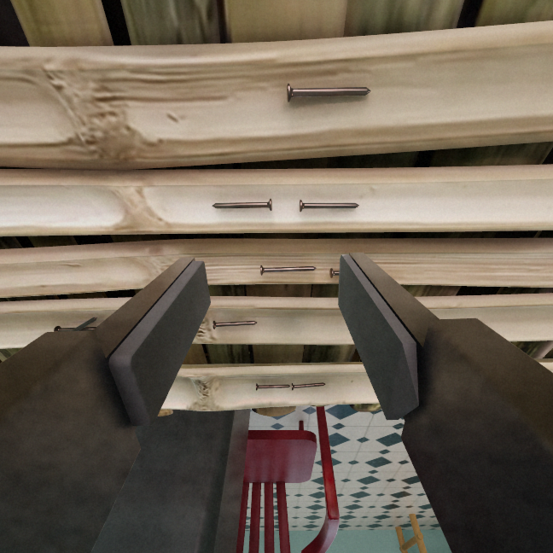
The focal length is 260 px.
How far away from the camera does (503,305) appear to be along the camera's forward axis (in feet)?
0.38

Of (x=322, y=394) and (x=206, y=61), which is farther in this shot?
(x=322, y=394)

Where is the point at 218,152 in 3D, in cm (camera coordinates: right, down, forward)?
(-1.8, -3.8, 8.4)

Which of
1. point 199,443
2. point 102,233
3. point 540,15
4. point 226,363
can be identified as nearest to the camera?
point 540,15

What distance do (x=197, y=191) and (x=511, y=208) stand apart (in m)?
0.11

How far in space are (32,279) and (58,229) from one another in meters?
0.03

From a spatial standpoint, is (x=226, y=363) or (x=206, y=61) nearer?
(x=206, y=61)

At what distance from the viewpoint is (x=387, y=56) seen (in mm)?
69

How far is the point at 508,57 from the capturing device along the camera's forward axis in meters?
0.07

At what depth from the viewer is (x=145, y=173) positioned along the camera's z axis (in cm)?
9.3

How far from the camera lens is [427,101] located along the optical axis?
7.7cm

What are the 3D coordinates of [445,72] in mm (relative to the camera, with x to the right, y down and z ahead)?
(46, -55, 72)

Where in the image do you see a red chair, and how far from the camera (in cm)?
(279, 462), 86.8 cm

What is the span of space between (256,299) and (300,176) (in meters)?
0.06

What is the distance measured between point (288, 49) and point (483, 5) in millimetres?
56

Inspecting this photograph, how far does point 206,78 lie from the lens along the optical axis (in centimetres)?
7.4

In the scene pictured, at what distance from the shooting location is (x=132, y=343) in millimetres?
41

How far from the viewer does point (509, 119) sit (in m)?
0.08
